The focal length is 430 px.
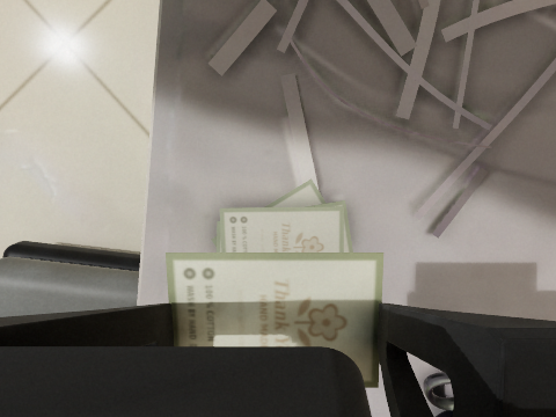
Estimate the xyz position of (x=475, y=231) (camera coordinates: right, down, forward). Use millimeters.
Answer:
(109, 12, 233)

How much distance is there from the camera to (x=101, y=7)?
2.889 feet

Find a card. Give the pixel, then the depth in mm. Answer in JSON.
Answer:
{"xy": [349, 243], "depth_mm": 231}

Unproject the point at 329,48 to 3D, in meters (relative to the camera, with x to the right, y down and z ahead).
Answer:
(0.026, -0.082, 0.219)

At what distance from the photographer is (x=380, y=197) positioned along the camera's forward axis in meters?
0.23

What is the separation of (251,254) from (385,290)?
13.5 cm

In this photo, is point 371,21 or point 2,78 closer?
point 371,21

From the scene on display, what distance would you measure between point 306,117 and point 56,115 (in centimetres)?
85.5

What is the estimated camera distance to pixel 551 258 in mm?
234

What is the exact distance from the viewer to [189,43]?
222mm

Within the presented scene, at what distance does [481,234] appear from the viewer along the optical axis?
9.17 inches

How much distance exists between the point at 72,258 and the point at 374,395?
0.76 metres

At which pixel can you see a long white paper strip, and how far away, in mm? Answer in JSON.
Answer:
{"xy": [305, 155], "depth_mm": 228}

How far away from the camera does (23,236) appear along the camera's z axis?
0.98m

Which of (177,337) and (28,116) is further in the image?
(28,116)

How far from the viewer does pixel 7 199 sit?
96.4 centimetres

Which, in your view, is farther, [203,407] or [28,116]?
[28,116]

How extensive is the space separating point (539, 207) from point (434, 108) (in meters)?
0.08

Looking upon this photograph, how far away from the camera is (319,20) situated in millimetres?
217
